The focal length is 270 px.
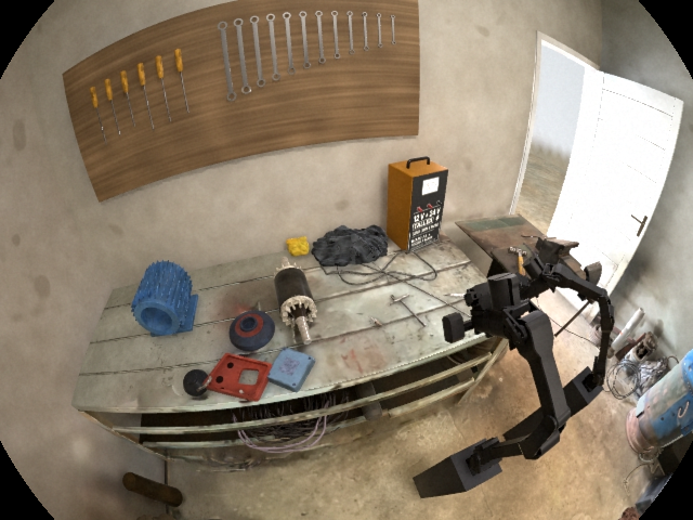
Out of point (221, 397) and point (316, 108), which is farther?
point (316, 108)

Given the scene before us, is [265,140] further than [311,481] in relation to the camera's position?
No

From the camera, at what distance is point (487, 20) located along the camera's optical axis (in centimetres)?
83.5

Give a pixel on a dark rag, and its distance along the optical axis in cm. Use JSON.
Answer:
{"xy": [342, 250], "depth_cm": 124.9}

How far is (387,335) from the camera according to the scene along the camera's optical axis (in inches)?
36.68

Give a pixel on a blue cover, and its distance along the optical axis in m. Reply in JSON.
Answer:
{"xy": [292, 378], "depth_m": 0.782}

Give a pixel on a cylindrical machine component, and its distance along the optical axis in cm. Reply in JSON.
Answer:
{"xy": [287, 293], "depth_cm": 93.8}

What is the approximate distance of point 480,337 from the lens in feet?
2.911

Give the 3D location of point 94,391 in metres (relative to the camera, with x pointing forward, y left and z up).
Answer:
(0.677, 1.058, -0.553)

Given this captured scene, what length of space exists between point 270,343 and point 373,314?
401 mm

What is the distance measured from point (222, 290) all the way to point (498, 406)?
69.93 inches

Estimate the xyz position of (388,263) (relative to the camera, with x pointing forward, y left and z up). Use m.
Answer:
(1.227, -0.192, -0.017)

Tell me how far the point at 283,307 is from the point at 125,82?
1120 millimetres

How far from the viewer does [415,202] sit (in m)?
1.118

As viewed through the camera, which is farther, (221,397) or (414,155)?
(414,155)

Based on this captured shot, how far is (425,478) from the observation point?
90.7 cm

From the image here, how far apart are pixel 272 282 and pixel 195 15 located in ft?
3.946

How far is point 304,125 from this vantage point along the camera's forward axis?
3.337ft

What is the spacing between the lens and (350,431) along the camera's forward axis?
1376 millimetres

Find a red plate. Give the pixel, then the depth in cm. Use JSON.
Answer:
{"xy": [221, 381], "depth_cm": 77.8}

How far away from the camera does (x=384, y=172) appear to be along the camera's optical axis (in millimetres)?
1265
